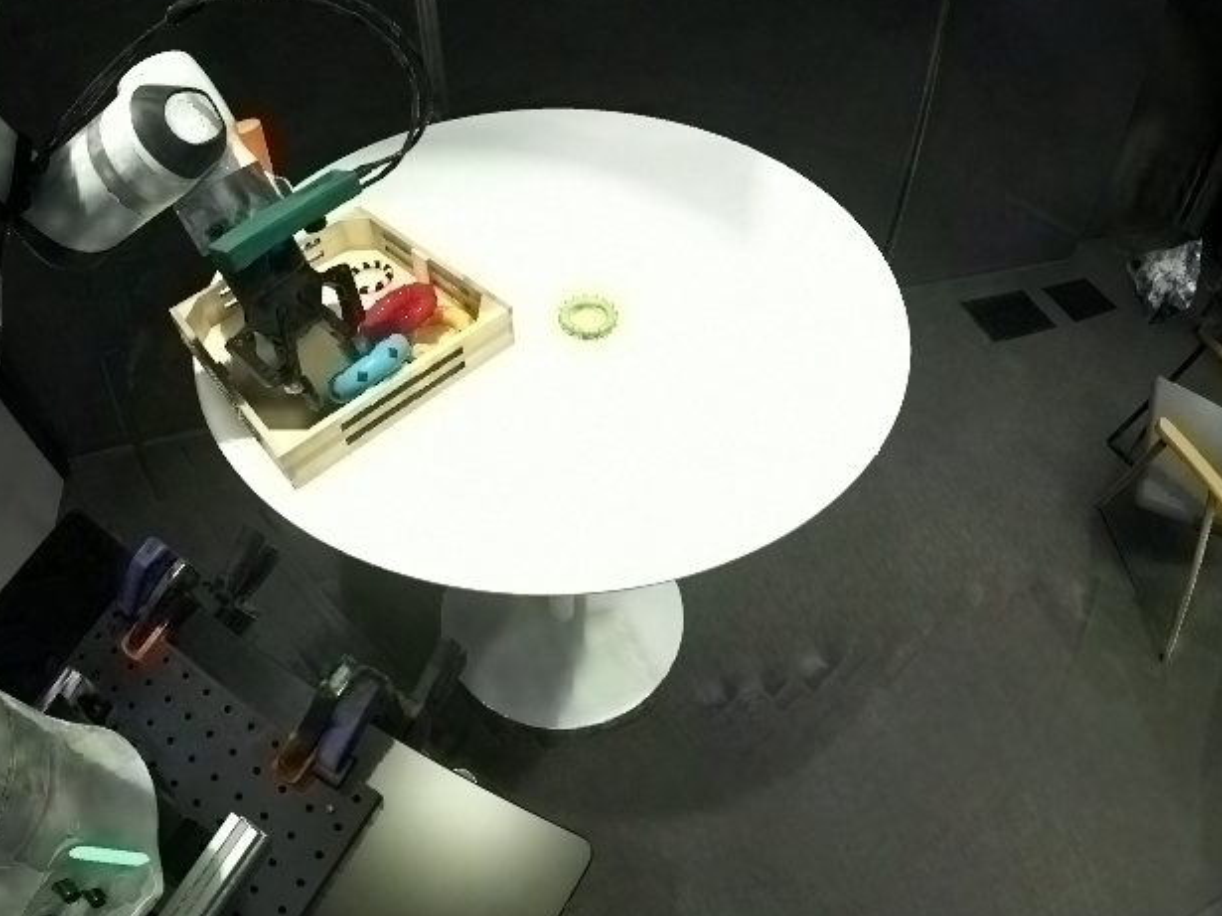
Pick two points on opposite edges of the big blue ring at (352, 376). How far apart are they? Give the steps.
Physical size ≈ 9.6 cm
Opposite edges: (329, 399), (409, 338)
Apparent size = √((409 − 329)² + (399 − 338)²) = 101 px
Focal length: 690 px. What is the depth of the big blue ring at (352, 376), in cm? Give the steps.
Distance from the camera = focal length × physical size ÷ apparent size = 690 × 9.6 ÷ 101 = 65.6 cm
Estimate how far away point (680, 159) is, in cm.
100.9
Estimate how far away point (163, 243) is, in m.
1.59
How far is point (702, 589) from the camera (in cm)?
166.0
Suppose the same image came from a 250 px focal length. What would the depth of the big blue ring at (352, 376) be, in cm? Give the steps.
Distance from the camera = focal length × physical size ÷ apparent size = 250 × 9.6 ÷ 101 = 23.8 cm
